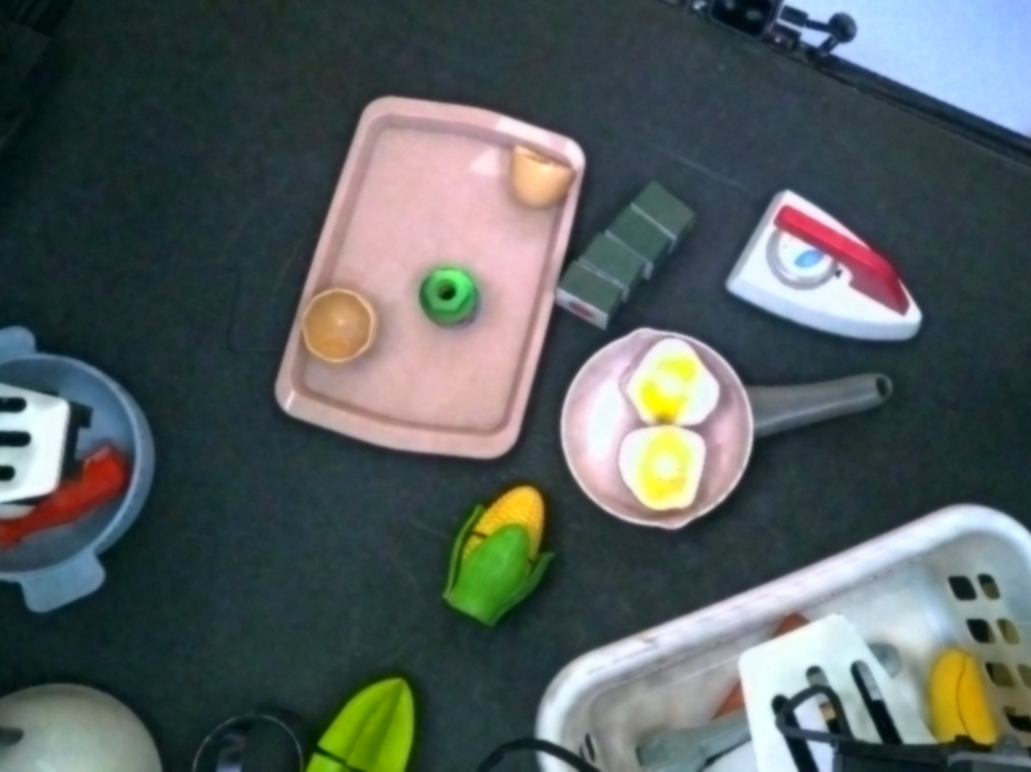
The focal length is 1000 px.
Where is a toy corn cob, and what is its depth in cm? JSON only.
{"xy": [487, 572], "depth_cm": 55.6}
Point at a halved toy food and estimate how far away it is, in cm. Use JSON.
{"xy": [678, 455], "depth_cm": 59.9}
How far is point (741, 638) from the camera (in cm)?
59.3
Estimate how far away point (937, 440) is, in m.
0.65
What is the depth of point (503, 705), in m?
0.58
